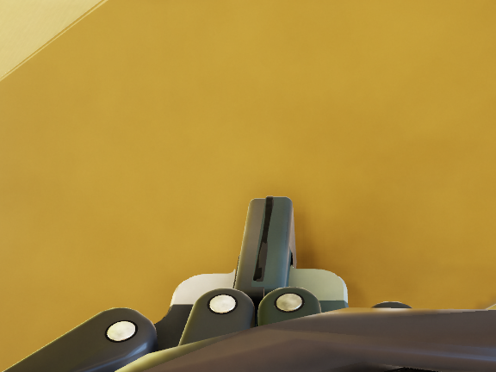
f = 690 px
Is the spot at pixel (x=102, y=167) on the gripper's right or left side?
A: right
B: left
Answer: B
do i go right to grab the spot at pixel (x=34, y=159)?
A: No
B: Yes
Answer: A
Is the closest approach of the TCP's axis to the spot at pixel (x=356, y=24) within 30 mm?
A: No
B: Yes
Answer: A
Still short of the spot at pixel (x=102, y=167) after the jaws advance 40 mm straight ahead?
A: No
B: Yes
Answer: B
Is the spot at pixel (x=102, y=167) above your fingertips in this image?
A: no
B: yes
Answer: B
